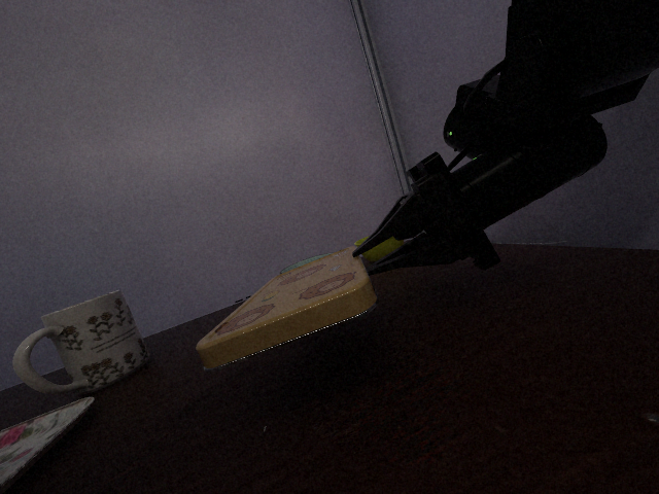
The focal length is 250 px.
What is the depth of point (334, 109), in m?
0.681
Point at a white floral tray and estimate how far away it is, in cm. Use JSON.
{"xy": [23, 449], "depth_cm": 25.0}
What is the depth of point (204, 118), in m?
0.616
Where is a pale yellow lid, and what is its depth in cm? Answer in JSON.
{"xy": [306, 294], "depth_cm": 17.2}
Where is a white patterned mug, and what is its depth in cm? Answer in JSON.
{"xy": [89, 327], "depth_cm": 34.3}
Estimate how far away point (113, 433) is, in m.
0.233
